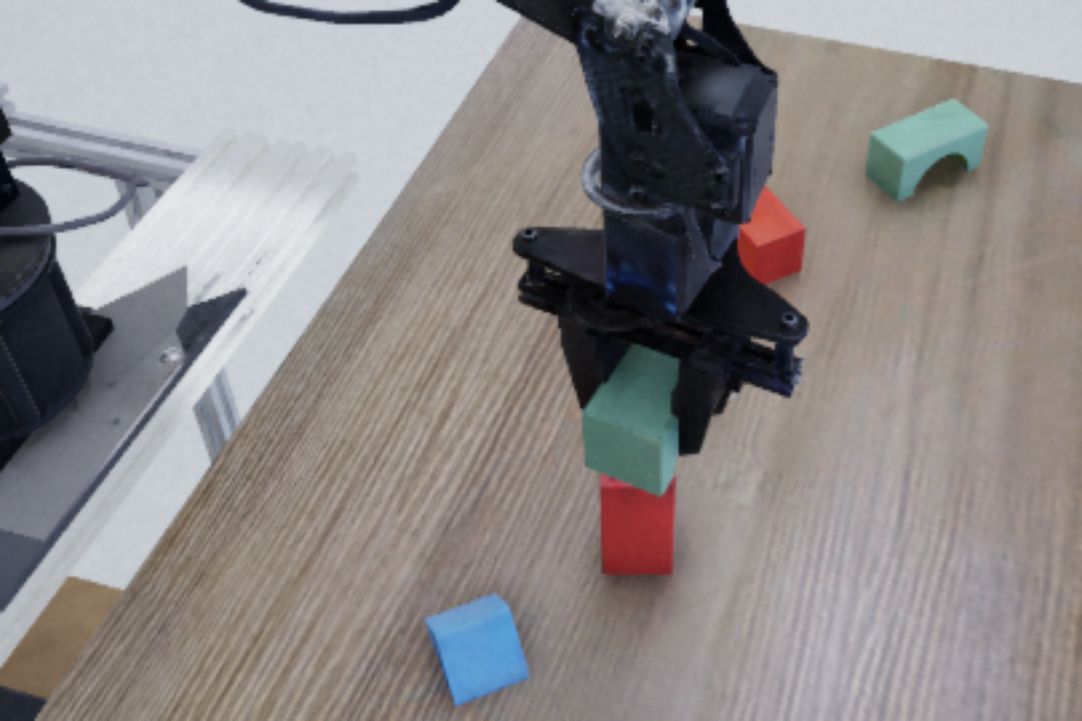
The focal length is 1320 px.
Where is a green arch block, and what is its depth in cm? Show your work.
Position in the image: (629, 425)
Opposite edges: (582, 420), (677, 420)
Apparent size = 677 - 582 = 95 px
Physical size: about 3.2 cm
Depth = focal length * physical size / apparent size = 1320 * 3.2 / 95 = 44.5 cm
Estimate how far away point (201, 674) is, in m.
0.497
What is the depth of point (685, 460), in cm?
58.1
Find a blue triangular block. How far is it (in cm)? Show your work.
Position in the image: (487, 658)
Opposite edges: (464, 606), (494, 691)
Apparent size = sqrt((494 - 464)^2 + (691 - 606)^2) = 90 px
Physical size: about 3.5 cm
Depth = focal length * physical size / apparent size = 1320 * 3.5 / 90 = 51.3 cm
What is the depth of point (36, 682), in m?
1.078
